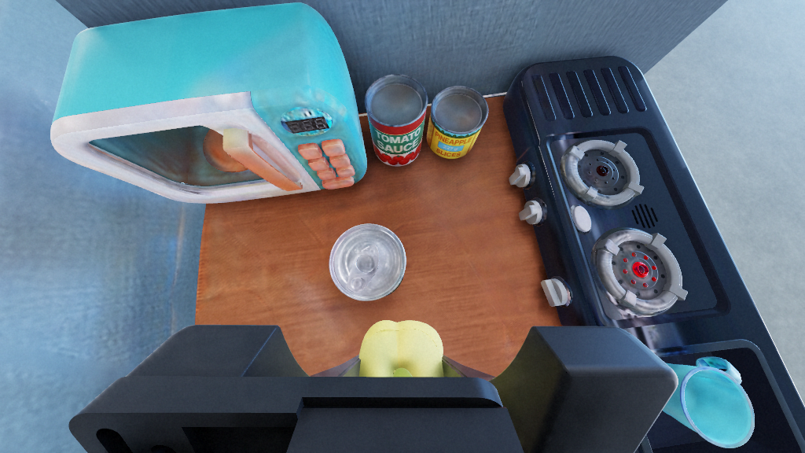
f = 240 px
fingertip approach offset of the turquoise toy microwave at column 125, row 120 (cm) = 7.8
jaw alignment to the turquoise toy microwave at column 125, row 120 (cm) = 19.1 to the left, then 13.6 up
the turquoise cup at column 710, row 403 fingertip range (cm) = 32.4
